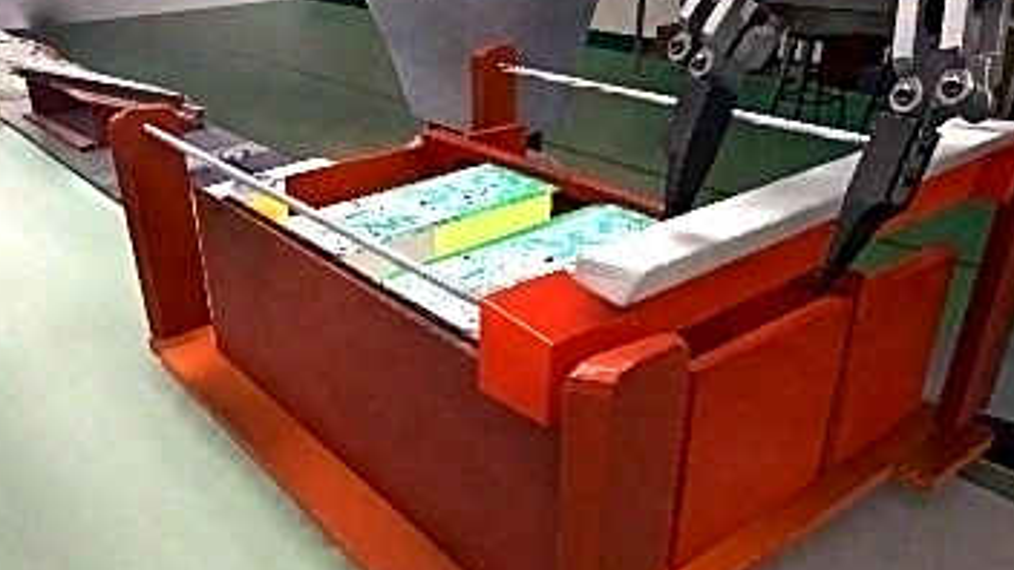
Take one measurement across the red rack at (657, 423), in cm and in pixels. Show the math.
True span ≈ 50.1 cm
Endpoints: (150, 346), (958, 469)
Apparent span = √((958 − 150)² + (469 − 346)²) = 817 px
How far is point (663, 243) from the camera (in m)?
0.28
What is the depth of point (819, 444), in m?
0.43
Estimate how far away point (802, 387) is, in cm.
40.0
